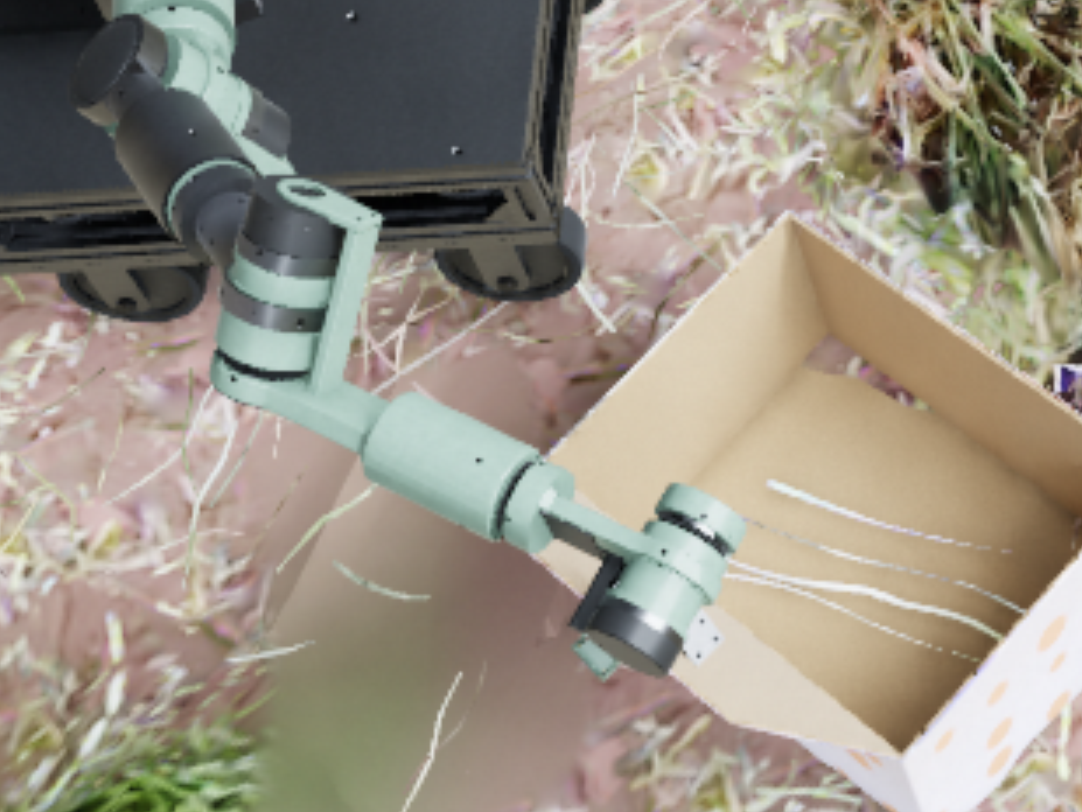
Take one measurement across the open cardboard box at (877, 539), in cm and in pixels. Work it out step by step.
Physical size ≈ 47.5 cm
Edges: (652, 346), (1068, 703)
Apparent size = √((1068 − 652)² + (703 − 346)²) = 548 px
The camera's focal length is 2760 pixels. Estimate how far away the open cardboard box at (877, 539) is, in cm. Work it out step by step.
Distance = focal length × physical size / apparent size = 2760 × 47.5 / 548 = 239.2 cm
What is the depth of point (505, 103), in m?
2.45
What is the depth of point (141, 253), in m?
2.57
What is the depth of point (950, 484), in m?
2.56
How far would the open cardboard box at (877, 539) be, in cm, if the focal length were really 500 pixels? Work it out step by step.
Distance = focal length × physical size / apparent size = 500 × 47.5 / 548 = 43.3 cm
